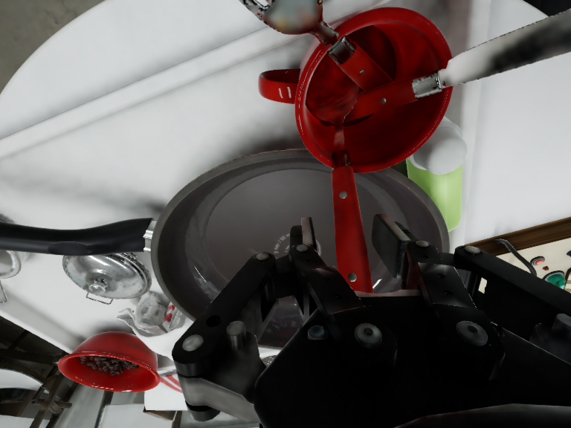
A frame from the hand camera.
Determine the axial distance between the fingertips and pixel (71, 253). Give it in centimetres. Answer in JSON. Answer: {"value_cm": 5.8}
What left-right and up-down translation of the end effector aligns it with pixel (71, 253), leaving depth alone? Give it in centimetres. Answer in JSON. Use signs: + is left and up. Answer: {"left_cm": 23.5, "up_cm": -5.5}
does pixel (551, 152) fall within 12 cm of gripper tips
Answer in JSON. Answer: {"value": false}
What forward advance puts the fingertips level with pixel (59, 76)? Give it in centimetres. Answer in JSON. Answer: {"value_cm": 9.7}
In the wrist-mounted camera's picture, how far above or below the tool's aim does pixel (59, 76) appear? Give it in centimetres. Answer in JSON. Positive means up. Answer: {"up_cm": 9.6}
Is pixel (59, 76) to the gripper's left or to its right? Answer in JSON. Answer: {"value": "left"}
